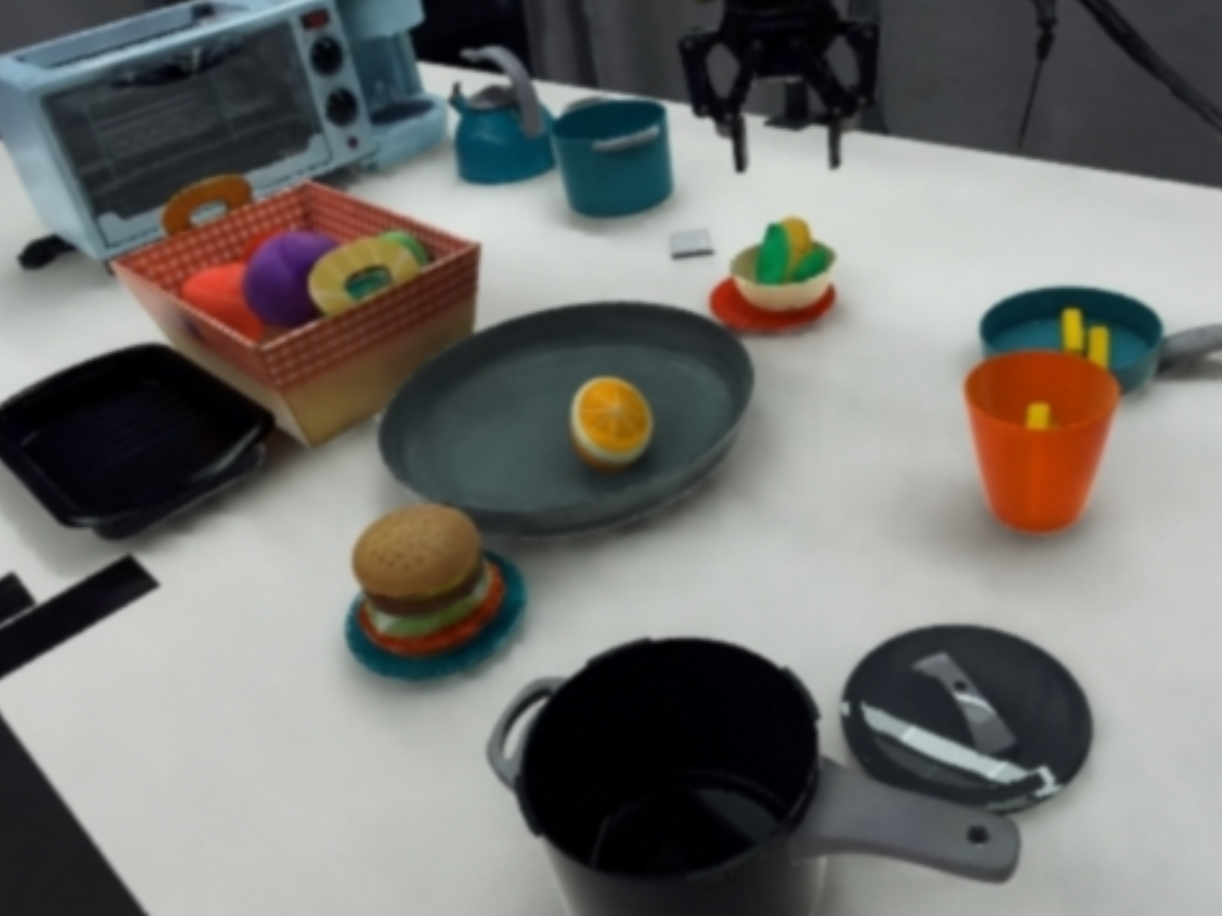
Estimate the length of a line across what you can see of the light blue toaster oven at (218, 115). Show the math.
Physical span ≈ 45.8 cm
Edges: (18, 176), (413, 56)
Apparent span = √((413 - 18)² + (176 - 56)²) = 413 px
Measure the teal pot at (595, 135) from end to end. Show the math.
Physical span ≈ 10.7 cm
Edges: (558, 166), (669, 144)
Apparent span = √((669 - 558)² + (166 - 144)²) = 113 px
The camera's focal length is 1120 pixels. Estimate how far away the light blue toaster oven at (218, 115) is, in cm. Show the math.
Depth = focal length × physical span / apparent span = 1120 × 45.8 / 413 = 124.2 cm
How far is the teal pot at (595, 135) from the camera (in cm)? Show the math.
Depth = focal length × physical span / apparent span = 1120 × 10.7 / 113 = 106.1 cm
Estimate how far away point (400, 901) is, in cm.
47.9
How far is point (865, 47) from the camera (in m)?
0.761
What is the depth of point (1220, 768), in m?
0.476
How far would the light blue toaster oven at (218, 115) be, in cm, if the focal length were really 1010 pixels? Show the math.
Depth = focal length × physical span / apparent span = 1010 × 45.8 / 413 = 112.0 cm
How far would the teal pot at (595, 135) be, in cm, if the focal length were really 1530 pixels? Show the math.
Depth = focal length × physical span / apparent span = 1530 × 10.7 / 113 = 144.9 cm
